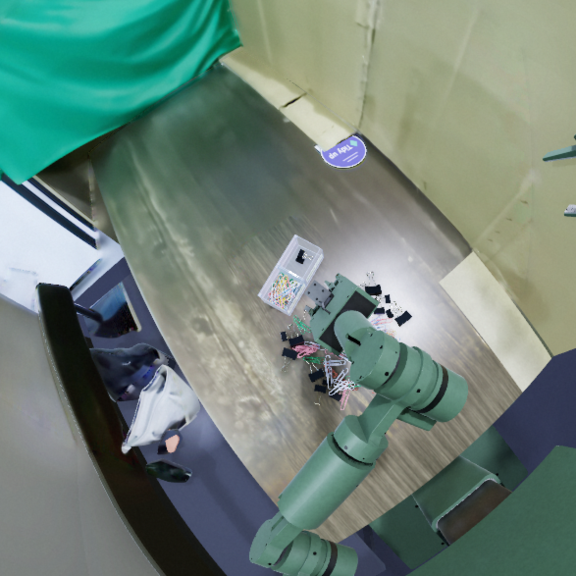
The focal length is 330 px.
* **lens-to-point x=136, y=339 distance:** 113 cm.
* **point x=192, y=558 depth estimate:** 67 cm.
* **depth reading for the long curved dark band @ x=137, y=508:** 69 cm.
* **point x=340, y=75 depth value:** 77 cm.
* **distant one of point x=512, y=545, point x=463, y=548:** Point x=463, y=548.
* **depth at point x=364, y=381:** 28 cm.
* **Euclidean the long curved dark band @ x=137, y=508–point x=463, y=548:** 80 cm.
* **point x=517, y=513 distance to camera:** 26 cm.
